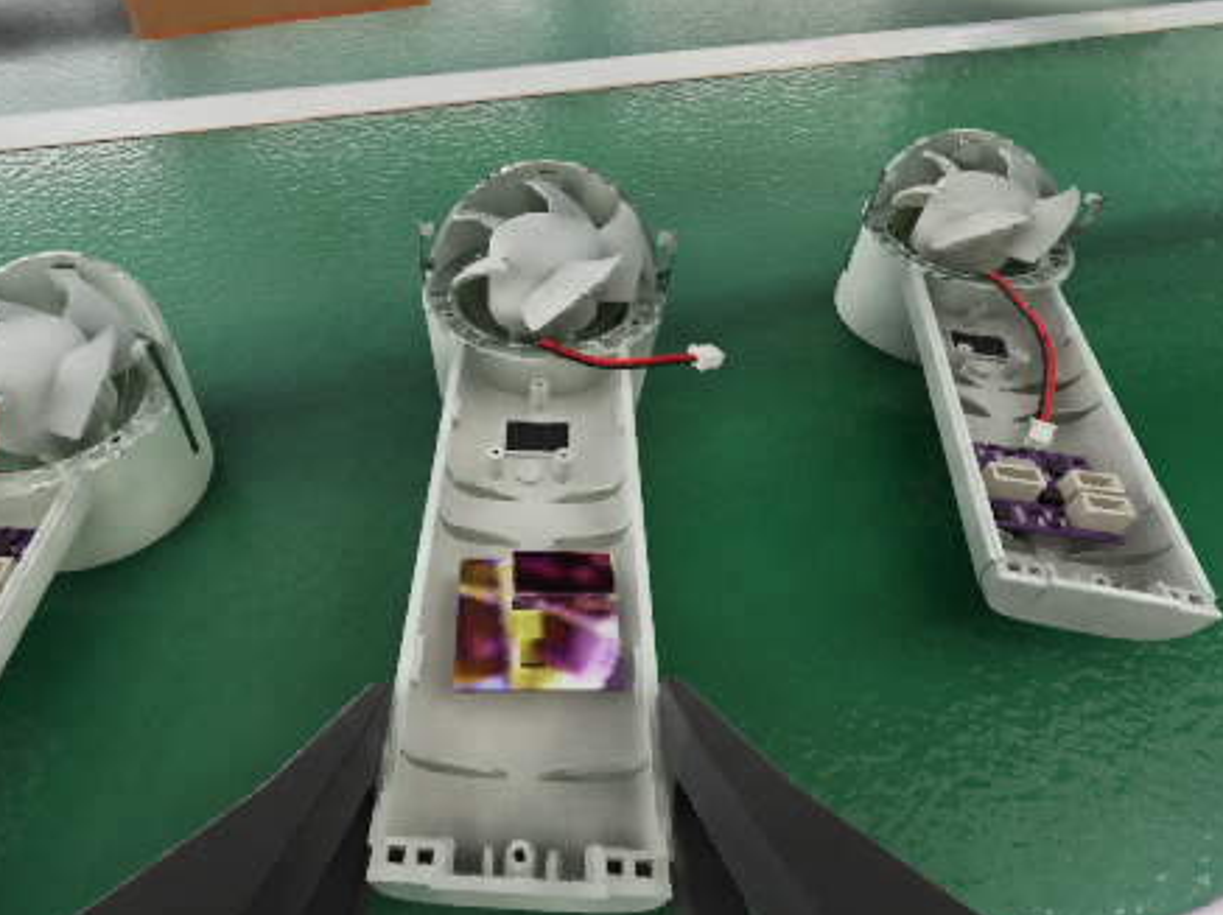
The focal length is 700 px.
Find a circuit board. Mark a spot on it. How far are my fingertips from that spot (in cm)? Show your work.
Where the fingertips would meet: pixel (524, 712), depth ≈ 11.1 cm
Circuit board: pixel (513, 644), depth ≈ 12.1 cm
Ahead = object depth - fingertip depth = 12.1 - 11.1 = 1.0 cm
Right of the fingertips ≈ -0.2 cm
Down from the fingertips ≈ -0.8 cm
Straight-line distance = √(ahead² + right² + down²) = √(1.0² + (-0.2)² + (-0.8)²) = 1.3 cm
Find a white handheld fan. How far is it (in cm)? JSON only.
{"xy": [583, 314], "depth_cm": 18.3}
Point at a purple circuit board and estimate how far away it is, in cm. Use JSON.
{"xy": [1022, 493], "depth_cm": 16.0}
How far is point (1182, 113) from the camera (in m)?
0.38
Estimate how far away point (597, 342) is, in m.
0.17
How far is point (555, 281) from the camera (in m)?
0.17
